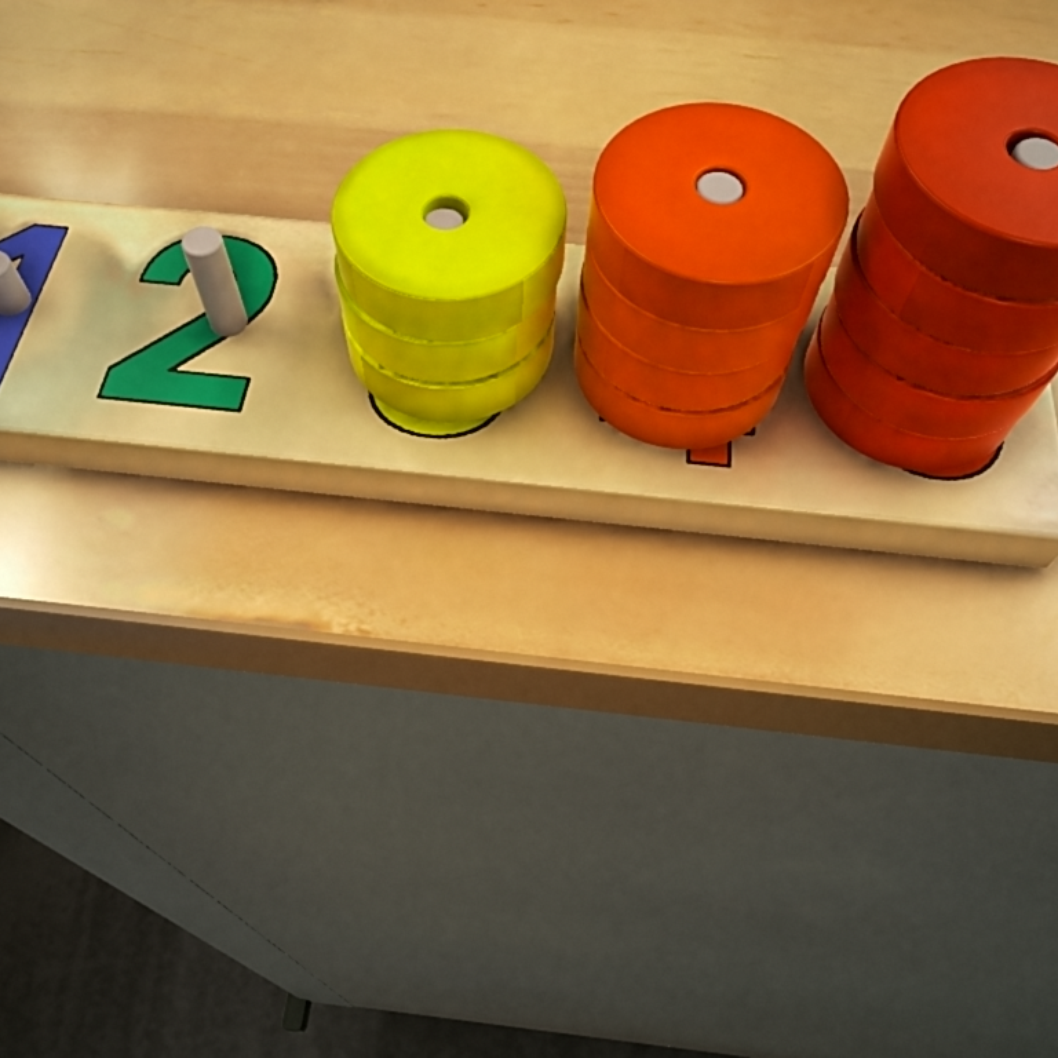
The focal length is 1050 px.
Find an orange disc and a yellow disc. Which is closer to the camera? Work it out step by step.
Orange disc: pixel (663, 277), depth ~ 14.6 cm
Yellow disc: pixel (433, 167), depth ~ 16.9 cm
Compare the depths: 14.6 < 16.9
Answer: orange disc
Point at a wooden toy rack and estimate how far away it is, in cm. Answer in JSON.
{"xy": [159, 317], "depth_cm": 19.4}
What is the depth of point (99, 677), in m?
0.204
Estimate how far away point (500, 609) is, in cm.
17.8
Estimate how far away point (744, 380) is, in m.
0.166
